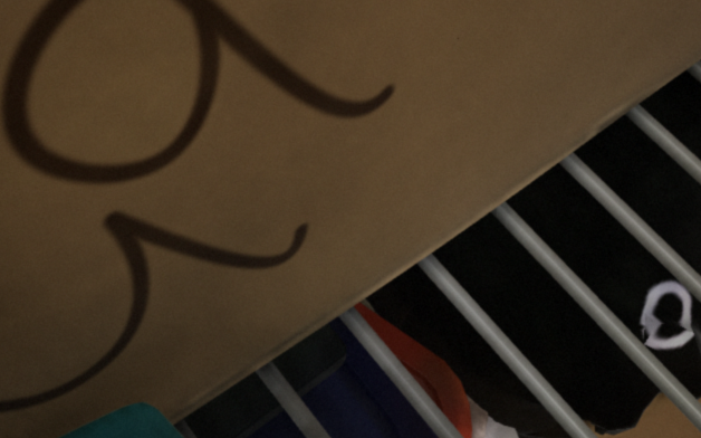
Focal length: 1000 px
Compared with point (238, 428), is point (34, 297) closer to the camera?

Yes.

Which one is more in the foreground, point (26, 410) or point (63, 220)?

That's point (63, 220).

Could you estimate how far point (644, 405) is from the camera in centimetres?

Point (644, 405) sits about 55.8 cm away.

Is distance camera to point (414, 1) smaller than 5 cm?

No.

